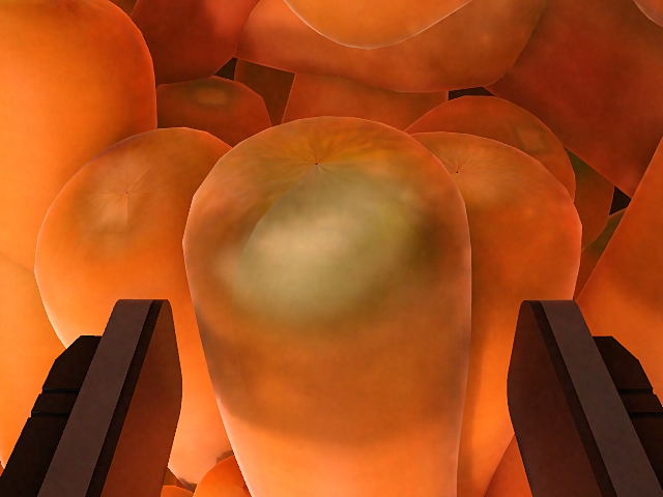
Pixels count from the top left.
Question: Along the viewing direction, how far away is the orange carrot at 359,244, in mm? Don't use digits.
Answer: Eighty-seven millimetres.

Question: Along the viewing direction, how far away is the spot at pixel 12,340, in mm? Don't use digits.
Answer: One hundred seventy-two millimetres.

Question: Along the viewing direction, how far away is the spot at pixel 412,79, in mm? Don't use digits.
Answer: One hundred sixty-four millimetres.

